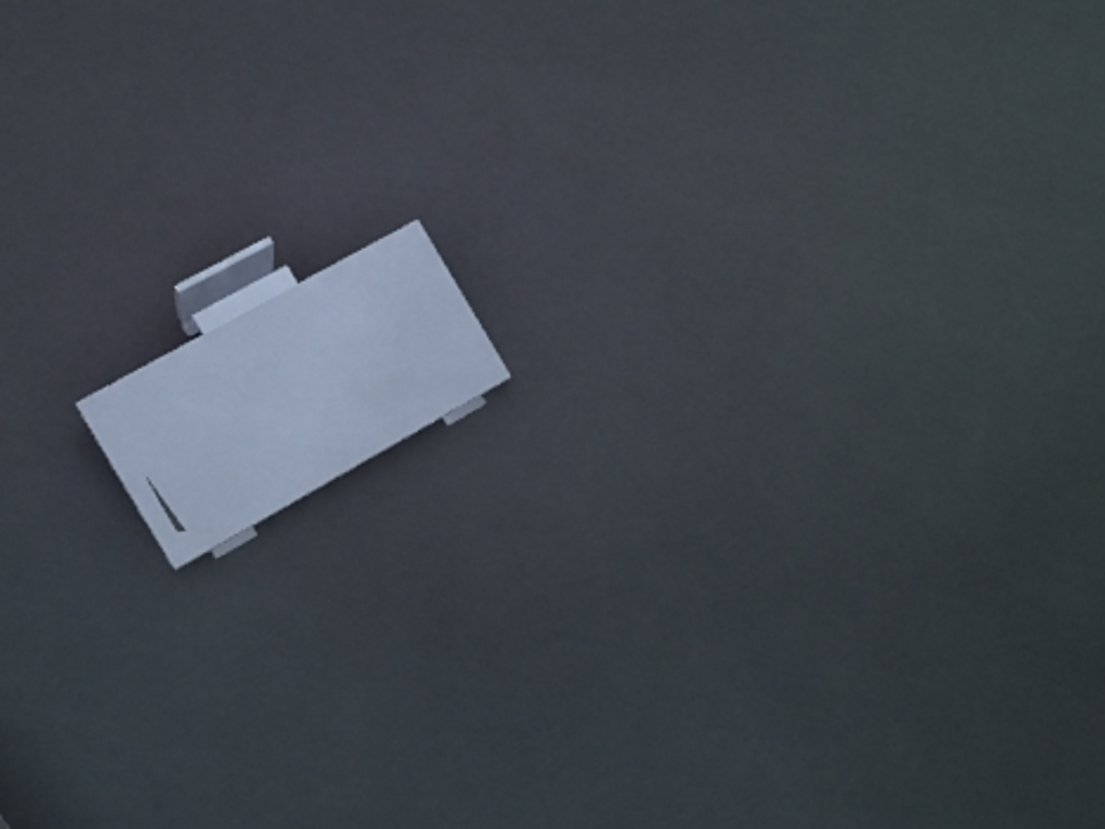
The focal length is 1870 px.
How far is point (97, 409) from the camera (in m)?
0.226
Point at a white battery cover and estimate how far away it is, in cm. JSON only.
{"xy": [293, 407], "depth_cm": 23.1}
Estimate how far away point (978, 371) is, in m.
0.247
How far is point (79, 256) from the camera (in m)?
0.241
